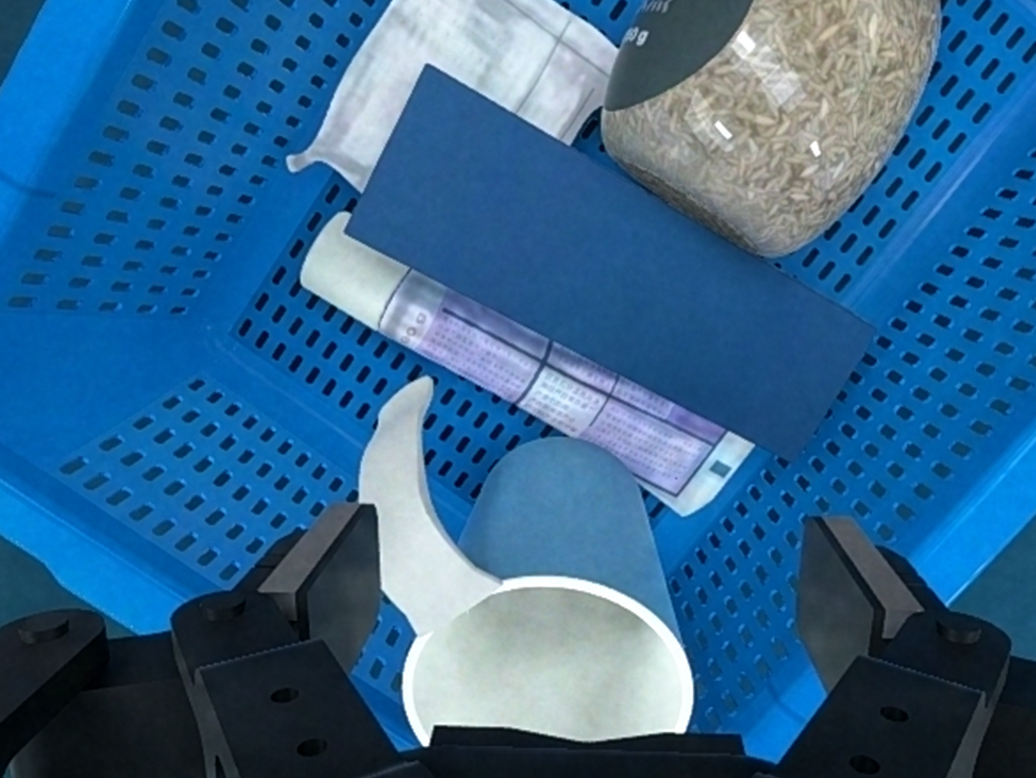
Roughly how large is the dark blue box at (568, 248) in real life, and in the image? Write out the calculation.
Actual size ≈ 16.1 cm
Edges: (383, 146), (836, 398)
Apparent size = sqrt((836 - 383)^2 + (398 - 146)^2) = 518 px
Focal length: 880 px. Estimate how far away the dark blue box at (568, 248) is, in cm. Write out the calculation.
Depth = focal length * actual size / apparent size = 880 * 16.1 / 518 = 27.4 cm
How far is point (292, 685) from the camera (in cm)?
8.2
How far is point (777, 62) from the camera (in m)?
0.219
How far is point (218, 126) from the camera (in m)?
0.257
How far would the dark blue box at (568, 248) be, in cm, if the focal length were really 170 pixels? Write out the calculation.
Depth = focal length * actual size / apparent size = 170 * 16.1 / 518 = 5.3 cm
